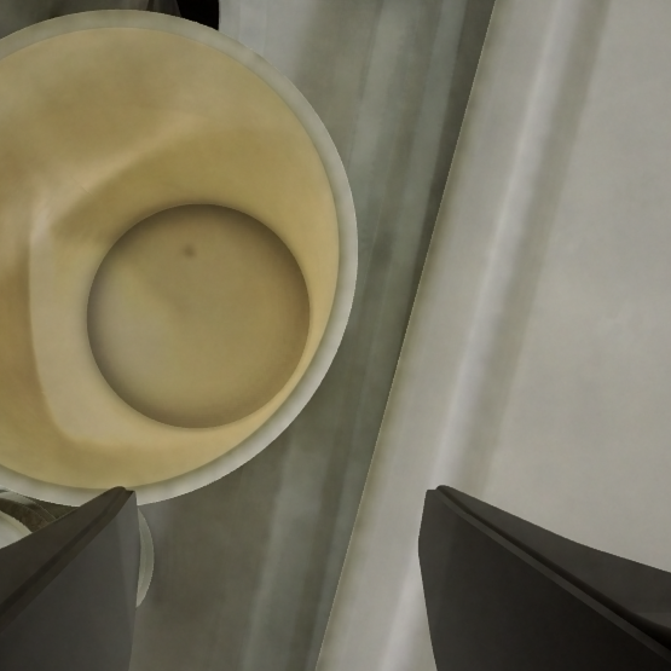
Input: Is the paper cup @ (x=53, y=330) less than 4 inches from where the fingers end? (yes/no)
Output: No
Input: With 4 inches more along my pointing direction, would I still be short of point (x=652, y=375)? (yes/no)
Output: No
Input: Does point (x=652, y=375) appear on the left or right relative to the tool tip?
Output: To grasp point (x=652, y=375), the jaws have to slide right.
